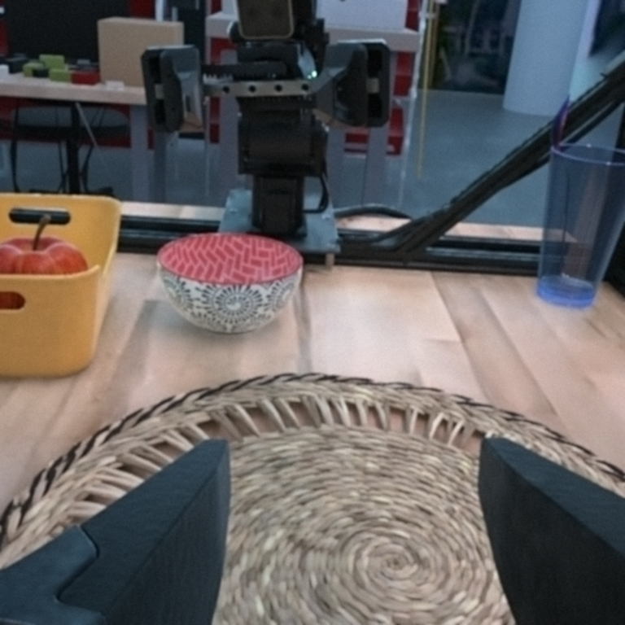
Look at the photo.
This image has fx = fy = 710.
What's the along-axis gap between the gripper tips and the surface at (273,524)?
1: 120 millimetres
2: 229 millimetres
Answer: 2
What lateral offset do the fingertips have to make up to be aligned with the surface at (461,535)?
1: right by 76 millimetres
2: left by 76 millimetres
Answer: 1
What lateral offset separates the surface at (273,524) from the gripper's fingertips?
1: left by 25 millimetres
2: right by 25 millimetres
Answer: 1
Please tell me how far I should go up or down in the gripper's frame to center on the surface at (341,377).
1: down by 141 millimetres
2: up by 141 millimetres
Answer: 1
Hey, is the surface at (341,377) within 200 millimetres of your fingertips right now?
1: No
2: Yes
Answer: 1
